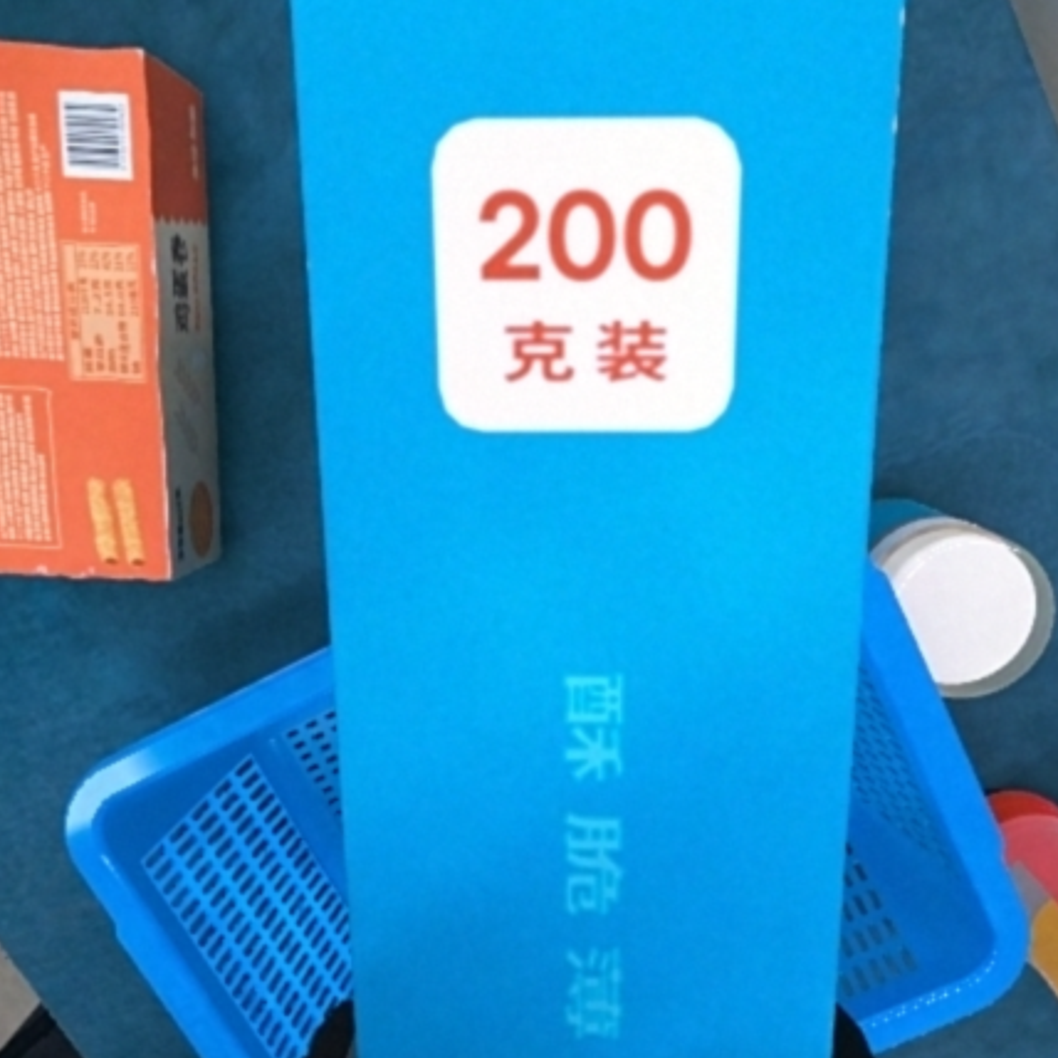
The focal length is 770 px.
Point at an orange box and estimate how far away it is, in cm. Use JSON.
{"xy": [48, 186], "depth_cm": 32.4}
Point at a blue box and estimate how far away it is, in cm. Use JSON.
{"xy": [705, 228], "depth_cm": 7.1}
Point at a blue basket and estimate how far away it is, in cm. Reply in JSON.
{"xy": [171, 767], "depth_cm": 31.5}
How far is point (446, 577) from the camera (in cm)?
7.8
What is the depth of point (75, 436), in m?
0.344
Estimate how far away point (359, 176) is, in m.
0.071
